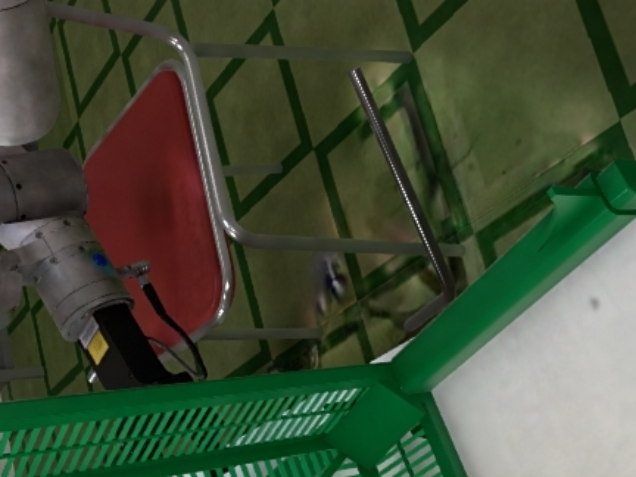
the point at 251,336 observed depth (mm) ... 1813
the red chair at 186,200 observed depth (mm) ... 1406
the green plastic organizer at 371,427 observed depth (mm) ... 534
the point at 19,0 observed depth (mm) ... 639
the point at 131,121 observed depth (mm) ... 1546
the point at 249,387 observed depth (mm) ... 474
